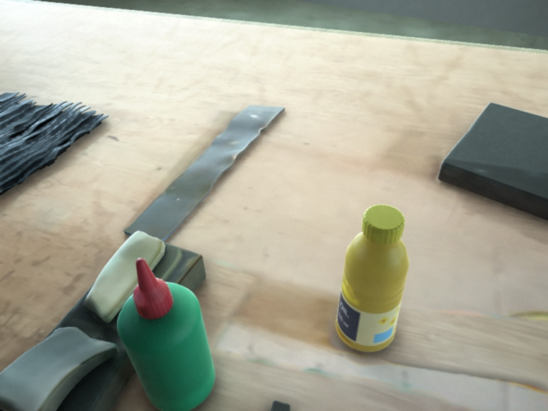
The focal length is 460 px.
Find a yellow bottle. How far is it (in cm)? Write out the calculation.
Pixel: (368, 302)
Endpoints: (341, 288), (401, 298)
Size in the image = √((401 − 341)² + (298 − 288)²) = 61 px
True size ≈ 4.2 cm
Distance = focal length × true size / size in the image = 460 × 4.2 / 61 = 31.7 cm
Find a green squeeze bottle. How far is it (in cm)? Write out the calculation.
Pixel: (159, 344)
Endpoints: (132, 363), (206, 335)
Size in the image = √((206 − 132)² + (363 − 335)²) = 79 px
True size ≈ 4.8 cm
Distance = focal length × true size / size in the image = 460 × 4.8 / 79 = 27.9 cm
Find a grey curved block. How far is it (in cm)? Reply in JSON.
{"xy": [24, 382], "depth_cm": 29.8}
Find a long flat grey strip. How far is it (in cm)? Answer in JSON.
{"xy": [178, 207], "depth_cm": 47.3}
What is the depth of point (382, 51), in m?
0.749
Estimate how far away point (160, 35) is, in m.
0.830
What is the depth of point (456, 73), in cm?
68.3
